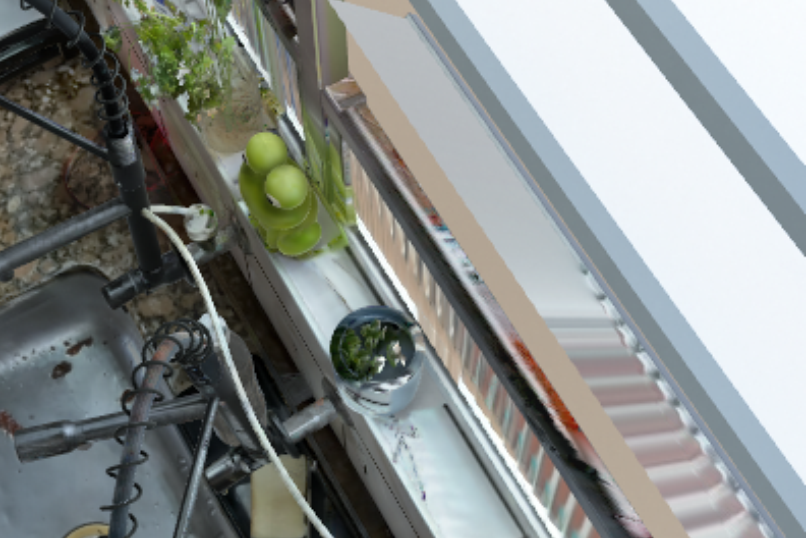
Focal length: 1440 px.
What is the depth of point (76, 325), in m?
1.668
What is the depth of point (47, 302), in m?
1.619
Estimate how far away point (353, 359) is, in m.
1.128
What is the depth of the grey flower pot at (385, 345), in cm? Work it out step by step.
True size: about 9.2 cm
Edge pixels: (377, 305), (377, 417)
Apparent size = 417 - 305 = 112 px
Distance from the camera = focal length * true size / apparent size = 1440 * 9.2 / 112 = 118.3 cm
